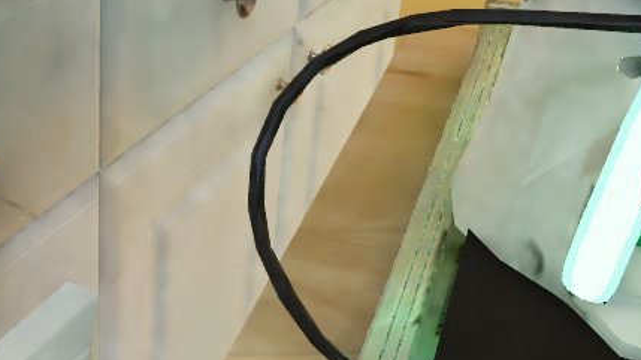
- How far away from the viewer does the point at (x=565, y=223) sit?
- It's 349 millimetres away.
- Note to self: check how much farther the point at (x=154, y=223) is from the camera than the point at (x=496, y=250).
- It's 452 millimetres deeper.
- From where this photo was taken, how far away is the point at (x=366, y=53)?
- Estimated at 1237 millimetres.
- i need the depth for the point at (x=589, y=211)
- Depth: 334 millimetres.
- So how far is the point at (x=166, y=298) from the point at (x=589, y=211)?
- Around 584 millimetres, point to point.
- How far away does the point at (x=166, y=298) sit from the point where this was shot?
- I'd estimate 874 millimetres.
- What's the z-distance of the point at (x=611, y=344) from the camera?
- 332 millimetres from the camera.
